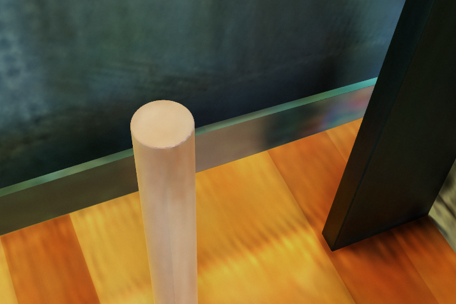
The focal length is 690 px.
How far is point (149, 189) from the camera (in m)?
0.174
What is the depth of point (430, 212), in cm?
28.5
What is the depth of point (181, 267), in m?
0.206
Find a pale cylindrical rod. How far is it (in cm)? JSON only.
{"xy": [168, 191], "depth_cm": 17.2}
